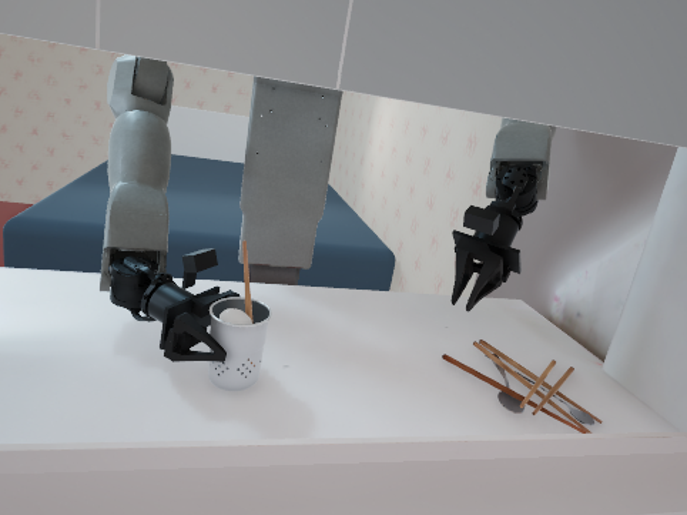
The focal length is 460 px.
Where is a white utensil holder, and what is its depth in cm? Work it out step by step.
Position in the image: (250, 341)
Opposite edges: (238, 390), (241, 296)
Span in pixels = sqrt((241 - 238)^2 + (390 - 296)^2) = 94 px
Actual span ≈ 12.7 cm
Depth = focal length * actual span / span in pixels = 460 * 12.7 / 94 = 62.1 cm
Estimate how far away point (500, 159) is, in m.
0.770
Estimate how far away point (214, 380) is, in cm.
61.6
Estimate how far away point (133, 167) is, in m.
0.765
